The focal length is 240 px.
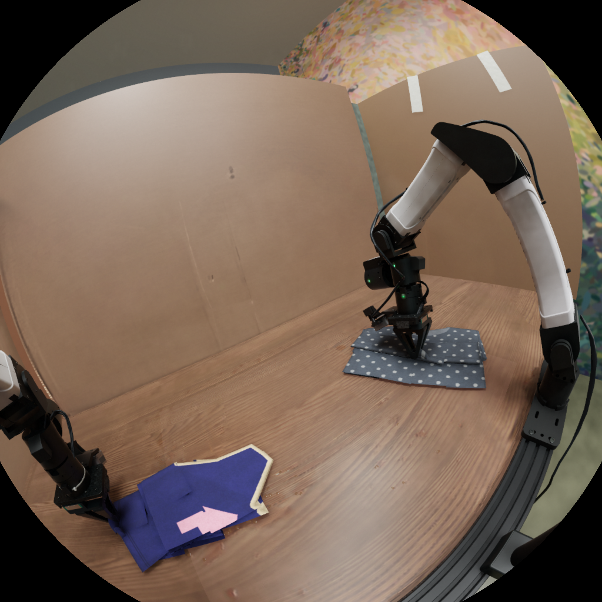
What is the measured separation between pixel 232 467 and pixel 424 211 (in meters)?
0.511

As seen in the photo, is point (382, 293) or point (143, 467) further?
point (382, 293)

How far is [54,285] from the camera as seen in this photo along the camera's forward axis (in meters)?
0.395

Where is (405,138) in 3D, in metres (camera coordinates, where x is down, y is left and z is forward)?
(-0.669, -0.430, 0.740)

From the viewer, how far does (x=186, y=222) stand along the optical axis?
58.7 centimetres

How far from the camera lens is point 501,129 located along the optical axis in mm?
414

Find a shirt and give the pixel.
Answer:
[228,485]

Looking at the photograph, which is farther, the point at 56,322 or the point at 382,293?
the point at 382,293

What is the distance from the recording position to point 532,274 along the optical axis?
0.659ft

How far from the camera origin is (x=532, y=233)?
0.182 meters

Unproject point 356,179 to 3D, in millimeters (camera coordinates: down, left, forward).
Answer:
(-503, -230, 868)

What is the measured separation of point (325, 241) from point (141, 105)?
2.644 ft

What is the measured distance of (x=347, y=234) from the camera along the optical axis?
890 mm

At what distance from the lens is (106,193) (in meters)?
0.440

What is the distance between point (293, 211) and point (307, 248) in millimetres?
139

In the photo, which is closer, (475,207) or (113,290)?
(113,290)

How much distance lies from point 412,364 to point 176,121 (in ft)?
2.965

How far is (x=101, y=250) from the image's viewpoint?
469 millimetres
